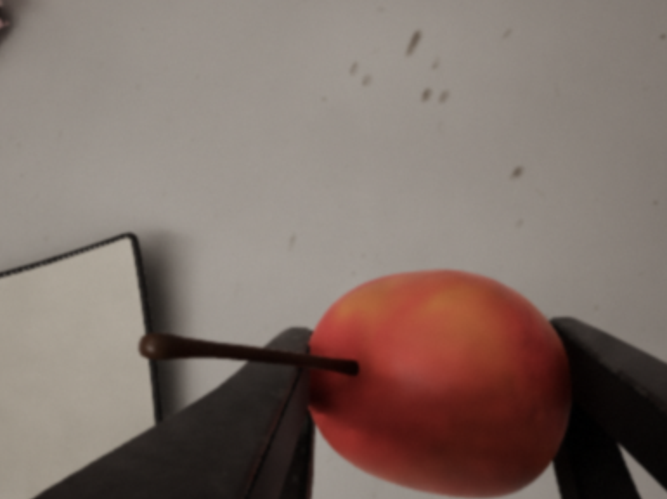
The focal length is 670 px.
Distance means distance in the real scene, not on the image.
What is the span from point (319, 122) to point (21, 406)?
0.754 ft

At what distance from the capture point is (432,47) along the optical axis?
427mm

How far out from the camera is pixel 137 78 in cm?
45.3

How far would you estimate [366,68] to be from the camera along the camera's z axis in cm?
42.8

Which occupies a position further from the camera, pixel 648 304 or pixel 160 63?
pixel 160 63

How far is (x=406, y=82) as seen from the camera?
41.8 cm

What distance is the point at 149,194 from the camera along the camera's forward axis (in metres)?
0.412

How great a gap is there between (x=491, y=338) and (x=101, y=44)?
45.4cm

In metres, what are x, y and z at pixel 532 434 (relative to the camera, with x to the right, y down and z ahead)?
(0.026, 0.024, 0.087)

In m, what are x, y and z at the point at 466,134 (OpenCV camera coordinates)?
(0.079, -0.068, 0.396)

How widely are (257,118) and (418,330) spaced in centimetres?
35.6

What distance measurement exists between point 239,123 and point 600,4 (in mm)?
241

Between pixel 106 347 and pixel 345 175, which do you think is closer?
pixel 106 347

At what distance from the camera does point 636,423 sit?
7.5 cm

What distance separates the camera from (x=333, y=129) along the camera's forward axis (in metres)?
0.412

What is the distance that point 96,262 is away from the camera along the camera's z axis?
0.370 m

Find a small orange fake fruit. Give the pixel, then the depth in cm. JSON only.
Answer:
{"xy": [407, 414], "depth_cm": 8.5}
